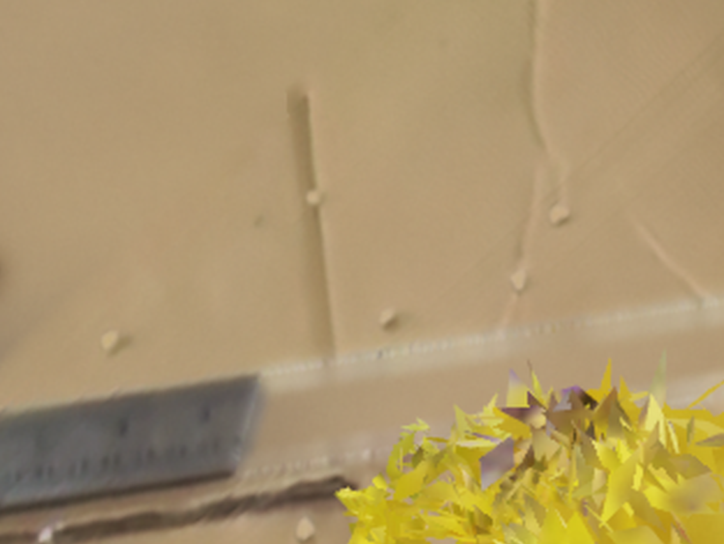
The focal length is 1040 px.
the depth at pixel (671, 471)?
Roughly 2.9 inches from the viewpoint.
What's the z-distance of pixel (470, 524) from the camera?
That's 4.7 inches.
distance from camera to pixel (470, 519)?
Roughly 4.7 inches.
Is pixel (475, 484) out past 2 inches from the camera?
yes
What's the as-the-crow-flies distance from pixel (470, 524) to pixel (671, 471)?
Roughly 1.9 inches in a straight line.
